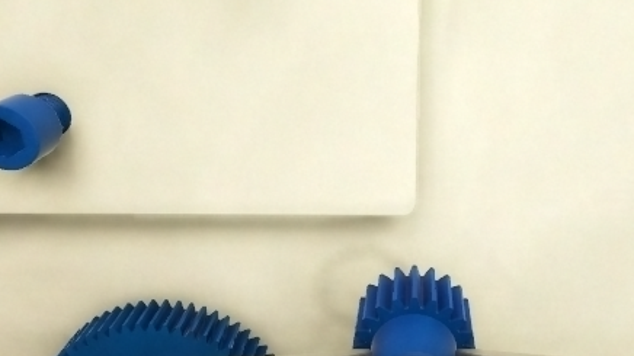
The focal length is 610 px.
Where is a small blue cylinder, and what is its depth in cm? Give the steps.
Pixel: (6, 122)
Edges: (5, 98), (37, 161)
Size in the image = √((37 − 5)² + (161 − 98)²) = 71 px
Real size ≈ 1.3 cm
Depth = focal length × real size / size in the image = 610 × 1.3 / 71 = 11.2 cm
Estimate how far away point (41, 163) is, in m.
0.127
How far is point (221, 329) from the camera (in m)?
0.150
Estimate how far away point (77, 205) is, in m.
0.130
